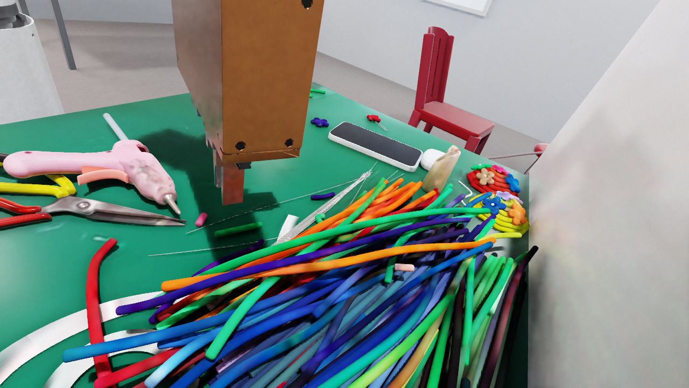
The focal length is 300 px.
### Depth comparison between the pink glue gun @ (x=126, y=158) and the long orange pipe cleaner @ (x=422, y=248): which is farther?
The pink glue gun.

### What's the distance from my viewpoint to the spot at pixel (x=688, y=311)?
14.7 cm.

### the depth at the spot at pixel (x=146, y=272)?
24.0 cm.

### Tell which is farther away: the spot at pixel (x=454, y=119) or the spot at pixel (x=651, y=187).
The spot at pixel (x=454, y=119).

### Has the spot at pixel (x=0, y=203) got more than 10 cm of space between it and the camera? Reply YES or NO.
YES.

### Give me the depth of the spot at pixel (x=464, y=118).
172.7 cm.

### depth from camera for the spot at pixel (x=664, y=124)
25.0 cm.

